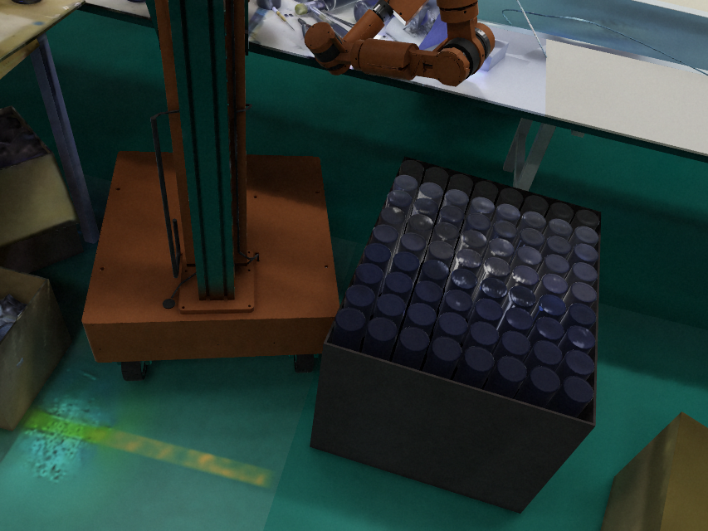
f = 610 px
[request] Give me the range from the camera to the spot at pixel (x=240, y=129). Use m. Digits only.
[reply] 1.2
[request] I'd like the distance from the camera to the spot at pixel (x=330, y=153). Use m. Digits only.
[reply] 2.4
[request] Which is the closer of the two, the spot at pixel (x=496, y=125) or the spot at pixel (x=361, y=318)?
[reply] spot at pixel (x=361, y=318)
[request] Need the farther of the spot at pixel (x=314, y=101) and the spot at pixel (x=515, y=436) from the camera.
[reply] spot at pixel (x=314, y=101)
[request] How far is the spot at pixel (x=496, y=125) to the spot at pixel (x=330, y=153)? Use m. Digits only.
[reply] 0.8
